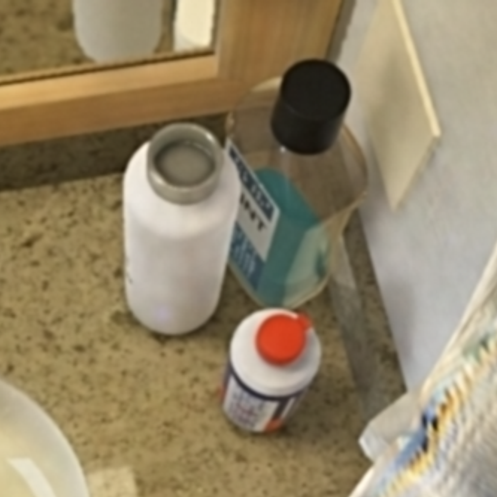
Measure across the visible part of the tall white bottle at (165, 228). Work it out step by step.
True size ~ 7.4 cm
Endpoints: (125, 228), (232, 228)
Size in the image = 232 - 125 = 107 px
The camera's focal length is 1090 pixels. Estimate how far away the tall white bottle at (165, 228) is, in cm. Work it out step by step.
Distance from the camera = focal length * true size / size in the image = 1090 * 7.4 / 107 = 75.4 cm
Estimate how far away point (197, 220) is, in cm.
70.4
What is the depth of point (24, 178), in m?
0.92
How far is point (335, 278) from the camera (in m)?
0.90
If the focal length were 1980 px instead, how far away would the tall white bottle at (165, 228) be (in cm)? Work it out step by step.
Distance from the camera = focal length * true size / size in the image = 1980 * 7.4 / 107 = 136.9 cm
